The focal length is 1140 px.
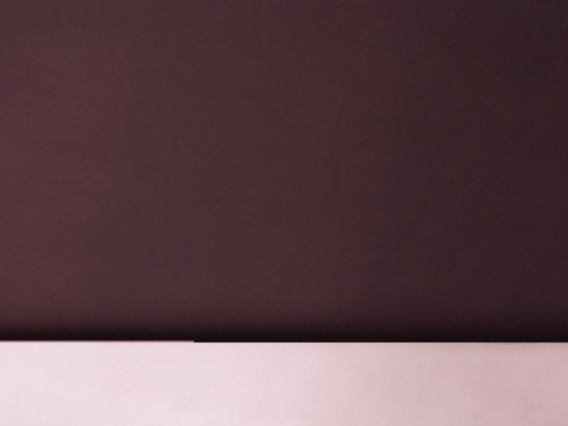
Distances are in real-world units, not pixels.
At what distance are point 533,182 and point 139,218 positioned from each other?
0.083 m

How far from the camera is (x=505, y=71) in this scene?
9.65 inches

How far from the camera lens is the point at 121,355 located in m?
0.220

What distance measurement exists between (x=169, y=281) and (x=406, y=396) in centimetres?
5.3

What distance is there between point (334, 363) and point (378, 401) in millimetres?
11

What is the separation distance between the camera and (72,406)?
217 millimetres

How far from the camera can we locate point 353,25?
9.62 inches

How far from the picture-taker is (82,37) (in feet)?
0.785

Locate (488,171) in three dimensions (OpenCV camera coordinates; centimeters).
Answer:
(4.3, -0.9, 24.0)

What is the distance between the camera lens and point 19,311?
22.6 centimetres

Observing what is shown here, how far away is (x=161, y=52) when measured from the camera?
24.0 cm

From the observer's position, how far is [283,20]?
0.243m

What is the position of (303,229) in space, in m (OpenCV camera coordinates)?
(0.004, 0.003, 0.234)

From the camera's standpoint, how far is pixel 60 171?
0.764 feet

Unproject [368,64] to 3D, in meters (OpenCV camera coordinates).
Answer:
(0.018, -0.032, 0.243)

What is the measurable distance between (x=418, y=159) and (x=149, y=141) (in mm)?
56

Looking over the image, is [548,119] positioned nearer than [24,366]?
No

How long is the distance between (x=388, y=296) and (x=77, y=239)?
2.53 inches

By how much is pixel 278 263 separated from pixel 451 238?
0.120 feet
